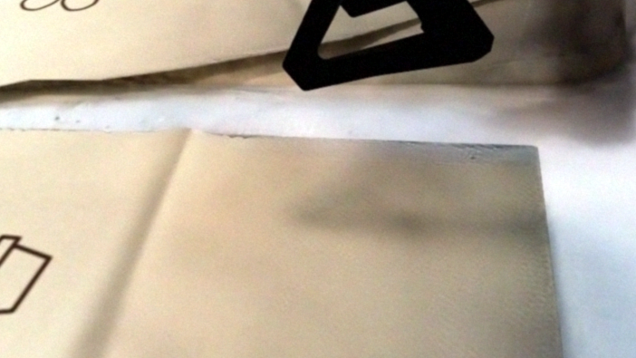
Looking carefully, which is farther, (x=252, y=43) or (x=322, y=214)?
(x=252, y=43)

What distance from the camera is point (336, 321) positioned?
0.359m

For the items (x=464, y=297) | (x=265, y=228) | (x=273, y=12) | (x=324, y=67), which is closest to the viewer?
(x=324, y=67)

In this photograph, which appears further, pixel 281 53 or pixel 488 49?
pixel 281 53

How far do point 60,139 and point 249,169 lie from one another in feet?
0.468

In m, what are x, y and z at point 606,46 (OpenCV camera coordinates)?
(0.192, -0.088, 0.523)

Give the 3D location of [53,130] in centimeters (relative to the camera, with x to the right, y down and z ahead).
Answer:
(-18.3, -3.3, 51.7)

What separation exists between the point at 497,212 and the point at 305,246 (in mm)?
104

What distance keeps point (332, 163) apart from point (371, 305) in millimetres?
119

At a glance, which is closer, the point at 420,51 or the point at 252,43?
the point at 420,51

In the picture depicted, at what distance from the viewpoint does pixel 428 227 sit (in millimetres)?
407

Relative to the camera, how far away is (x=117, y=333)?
1.170ft

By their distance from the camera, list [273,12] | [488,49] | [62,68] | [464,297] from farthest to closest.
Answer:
[273,12] > [62,68] > [464,297] > [488,49]

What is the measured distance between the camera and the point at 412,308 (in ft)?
1.187

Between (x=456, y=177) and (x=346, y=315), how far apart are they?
12.2 cm

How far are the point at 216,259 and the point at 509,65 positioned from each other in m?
0.248

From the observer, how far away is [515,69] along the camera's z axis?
0.519 meters

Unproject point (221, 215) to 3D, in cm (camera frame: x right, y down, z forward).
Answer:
(-5.5, 2.1, 42.8)

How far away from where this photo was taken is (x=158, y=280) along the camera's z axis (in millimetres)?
388

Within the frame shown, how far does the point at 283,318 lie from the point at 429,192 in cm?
12.0

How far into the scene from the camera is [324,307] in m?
0.366

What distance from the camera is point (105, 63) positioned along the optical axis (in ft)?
1.828

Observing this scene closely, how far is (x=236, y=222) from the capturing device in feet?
1.386
